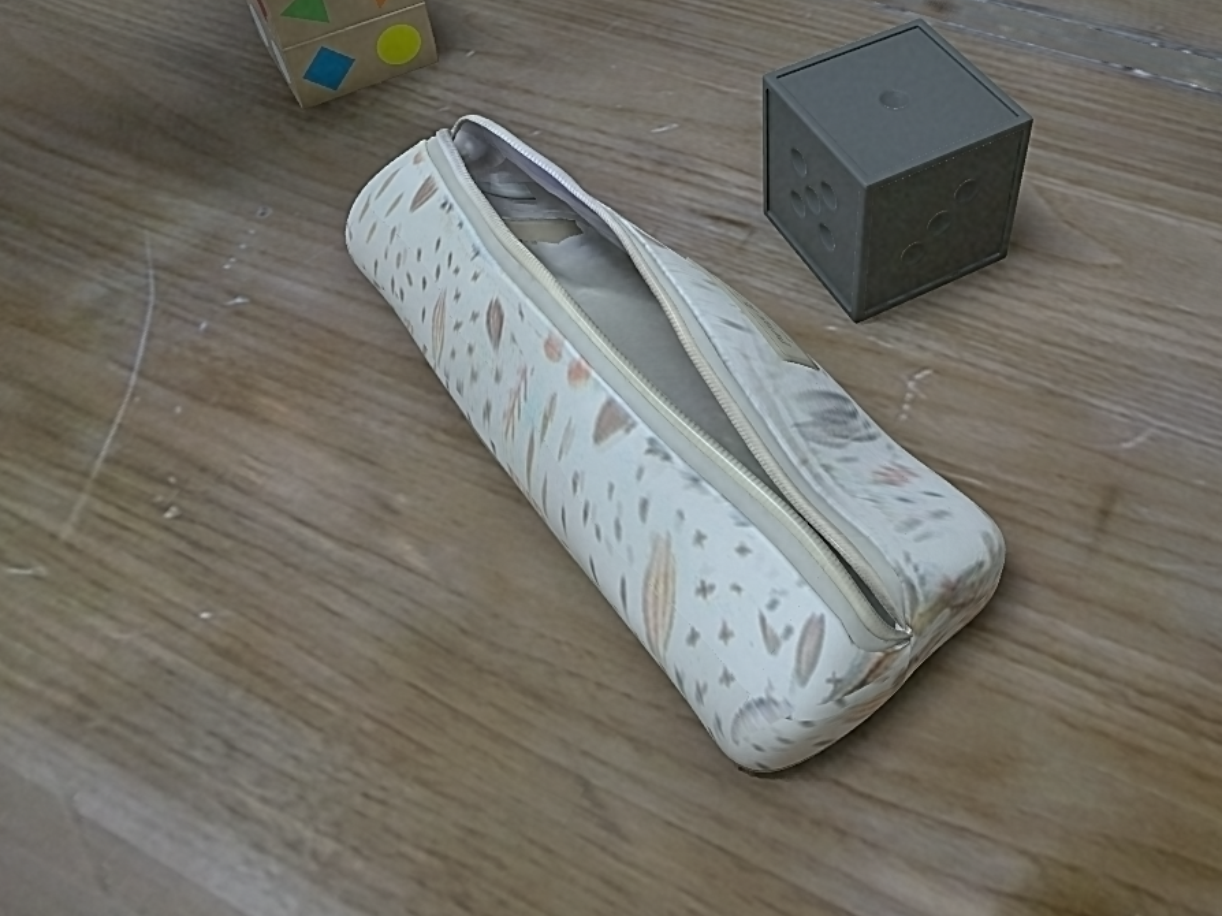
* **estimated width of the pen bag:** 7.6 centimetres
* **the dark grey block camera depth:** 32.4 centimetres
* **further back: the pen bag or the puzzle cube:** the puzzle cube
